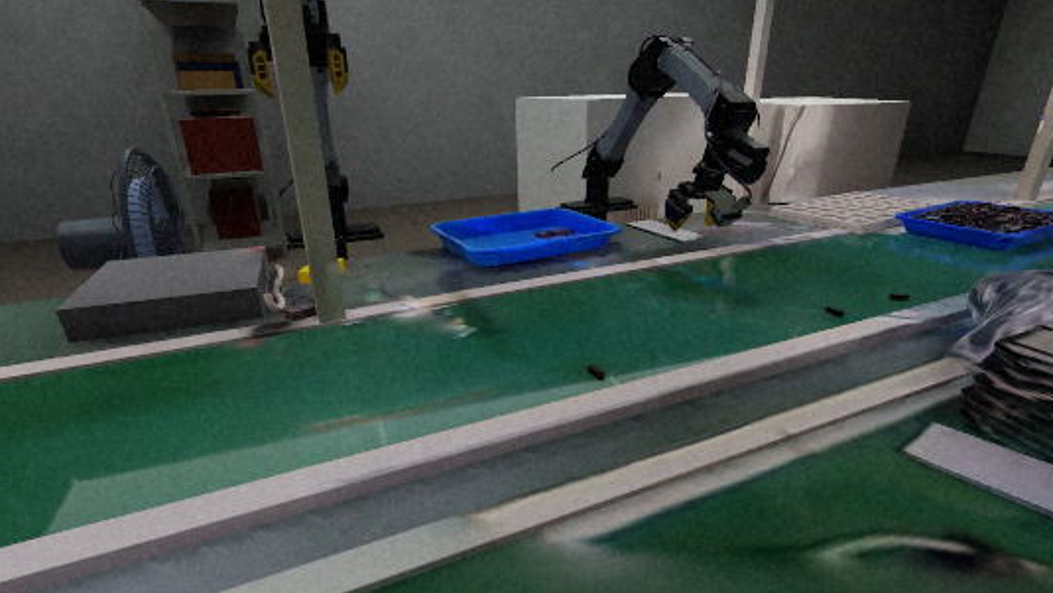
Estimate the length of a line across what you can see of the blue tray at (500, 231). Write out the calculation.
True span ≈ 38.0 cm
Edges: (444, 246), (617, 224)
Span in the image = √((617 − 444)² + (246 − 224)²) = 174 px
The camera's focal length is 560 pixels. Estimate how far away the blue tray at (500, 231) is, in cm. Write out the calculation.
Distance = focal length × true span ÷ span in the image = 560 × 38.0 ÷ 174 = 122.3 cm
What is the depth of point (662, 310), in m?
0.897
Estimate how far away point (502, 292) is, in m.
0.969
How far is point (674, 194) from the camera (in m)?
1.188
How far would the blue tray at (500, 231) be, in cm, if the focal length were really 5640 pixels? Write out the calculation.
Distance = focal length × true span ÷ span in the image = 5640 × 38.0 ÷ 174 = 1231.7 cm
